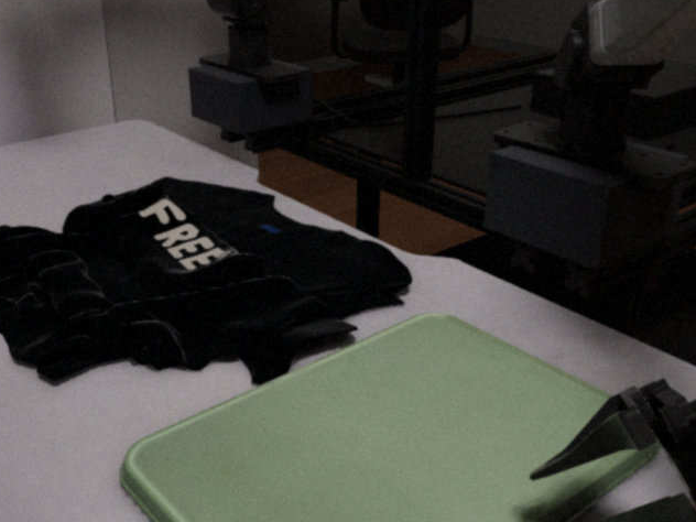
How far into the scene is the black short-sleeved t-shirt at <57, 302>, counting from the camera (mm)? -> approximately 805 millimetres
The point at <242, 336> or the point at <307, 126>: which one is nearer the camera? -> the point at <242, 336>
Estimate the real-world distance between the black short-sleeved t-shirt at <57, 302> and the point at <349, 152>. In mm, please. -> approximately 597 millimetres
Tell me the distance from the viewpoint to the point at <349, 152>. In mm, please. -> approximately 1278 millimetres
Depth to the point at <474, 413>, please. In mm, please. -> approximately 669 millimetres
